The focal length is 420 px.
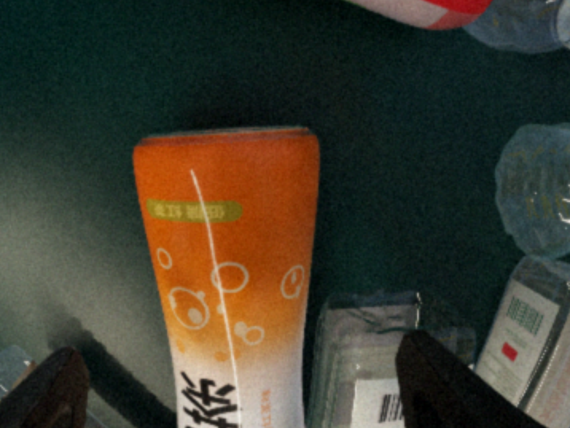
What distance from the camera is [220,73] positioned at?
0.531ft

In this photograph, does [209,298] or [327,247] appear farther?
[327,247]

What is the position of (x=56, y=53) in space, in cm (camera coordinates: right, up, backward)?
(-9.5, 6.8, -15.0)

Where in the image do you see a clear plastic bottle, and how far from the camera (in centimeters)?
[551,198], 14.0 centimeters

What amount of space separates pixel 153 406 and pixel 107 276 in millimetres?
72

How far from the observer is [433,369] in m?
0.081

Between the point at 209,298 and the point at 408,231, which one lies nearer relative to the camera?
the point at 209,298

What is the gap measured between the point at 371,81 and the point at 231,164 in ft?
0.299

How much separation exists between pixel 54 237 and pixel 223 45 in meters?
0.111

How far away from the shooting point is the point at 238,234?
0.115 m

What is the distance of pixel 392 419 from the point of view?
0.136 metres

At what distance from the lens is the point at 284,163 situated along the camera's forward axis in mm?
115

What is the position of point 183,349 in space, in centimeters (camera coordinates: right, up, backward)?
(-3.2, -4.5, -13.2)

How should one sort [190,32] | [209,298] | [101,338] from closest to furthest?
[209,298], [190,32], [101,338]

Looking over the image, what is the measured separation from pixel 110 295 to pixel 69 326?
2.9 cm

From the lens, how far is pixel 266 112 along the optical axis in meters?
0.167

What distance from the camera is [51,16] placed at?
0.480 ft

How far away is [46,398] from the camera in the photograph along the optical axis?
0.230ft
